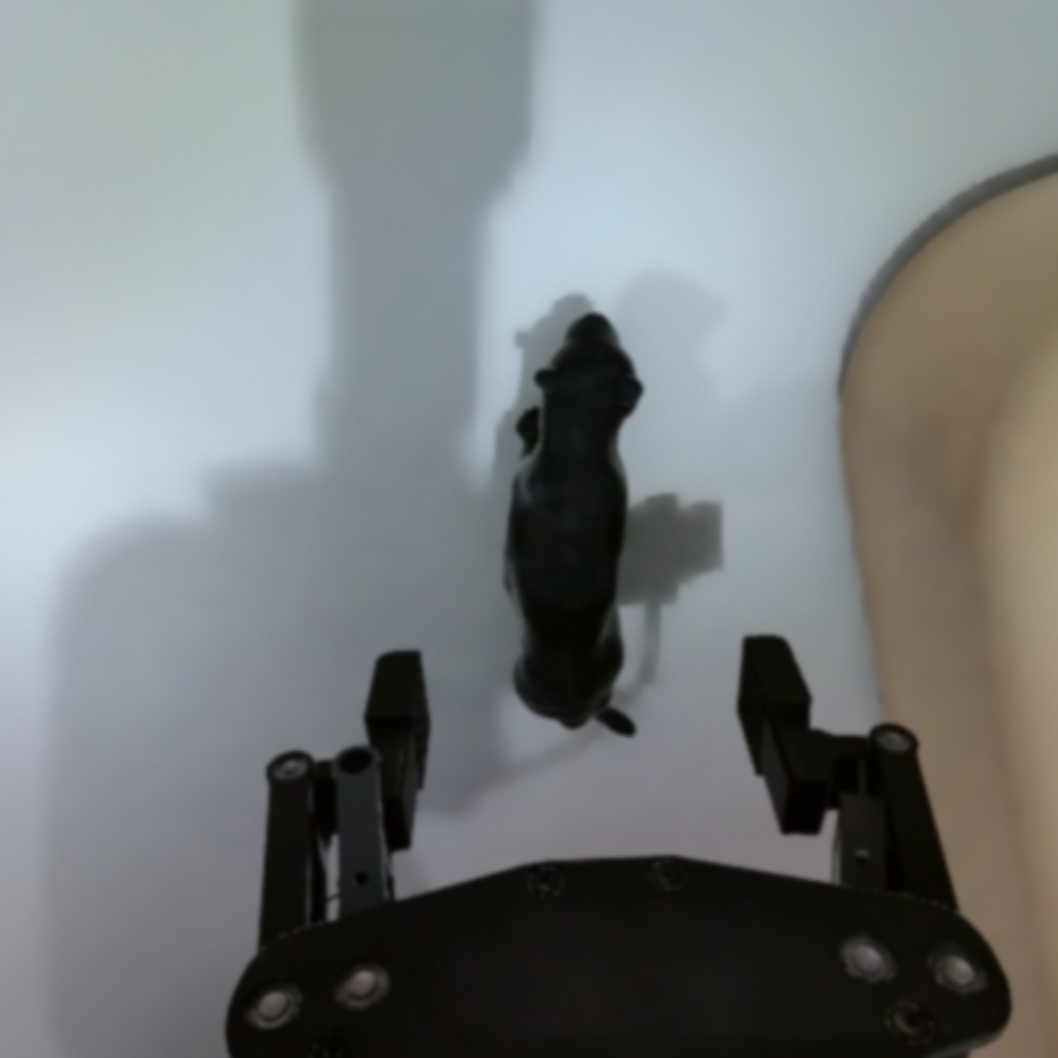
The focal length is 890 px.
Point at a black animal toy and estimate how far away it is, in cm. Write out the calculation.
Pixel: (572, 547)
Opposite edges: (568, 728), (576, 318)
Size in the image = sqrt((576 - 568)**2 + (728 - 318)**2) = 410 px
Actual size ~ 8.8 cm
Distance = focal length * actual size / size in the image = 890 * 8.8 / 410 = 19.1 cm
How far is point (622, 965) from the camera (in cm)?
10.6
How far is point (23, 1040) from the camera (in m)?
0.289
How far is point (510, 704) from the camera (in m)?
0.250
